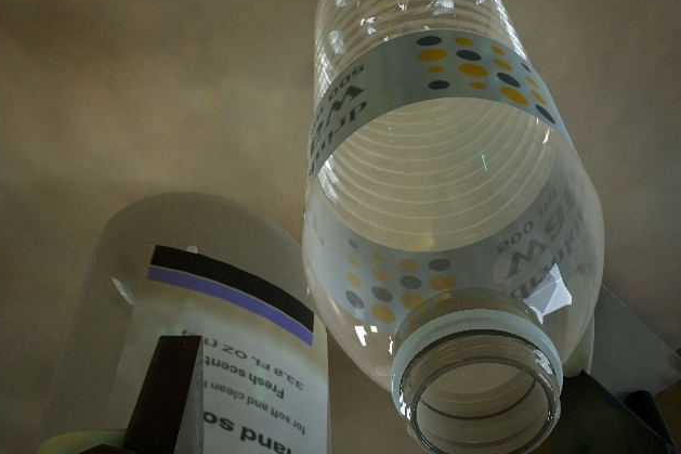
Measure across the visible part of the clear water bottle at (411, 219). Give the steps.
True size: about 5.7 cm
Edges: (304, 219), (602, 219)
Size in pixels = 602 - 304 = 298 px
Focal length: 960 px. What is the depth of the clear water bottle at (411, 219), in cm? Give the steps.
Distance from the camera = focal length * true size / size in pixels = 960 * 5.7 / 298 = 18.4 cm
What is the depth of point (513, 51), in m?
0.223
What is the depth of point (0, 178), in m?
0.359
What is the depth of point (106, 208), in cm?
36.5
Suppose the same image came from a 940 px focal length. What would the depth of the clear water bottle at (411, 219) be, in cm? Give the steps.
Distance from the camera = focal length * true size / size in pixels = 940 * 5.7 / 298 = 18.0 cm
